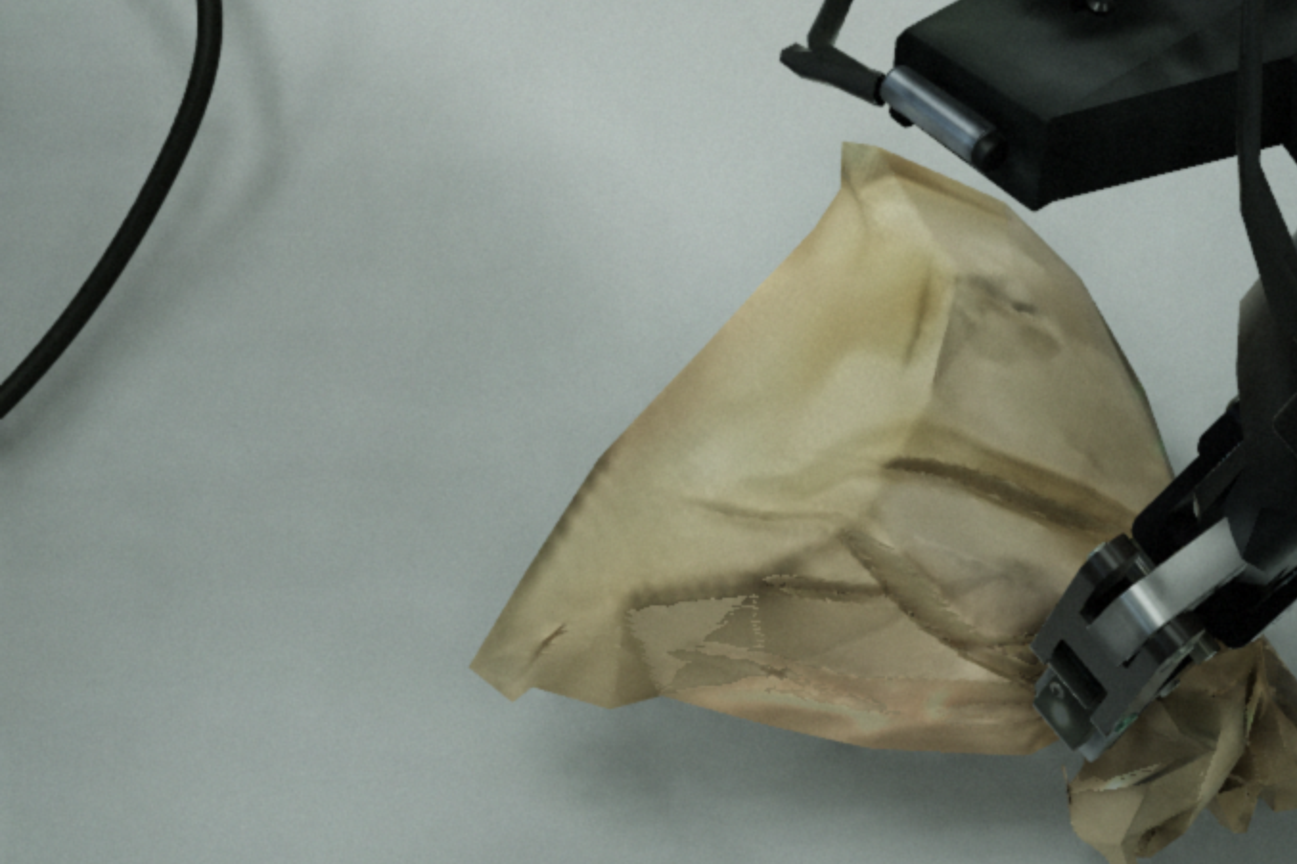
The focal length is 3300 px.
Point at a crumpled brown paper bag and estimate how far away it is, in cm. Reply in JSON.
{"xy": [801, 506], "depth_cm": 71.0}
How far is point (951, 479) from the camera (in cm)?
71.5
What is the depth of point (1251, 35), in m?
0.567
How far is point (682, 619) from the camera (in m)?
0.724
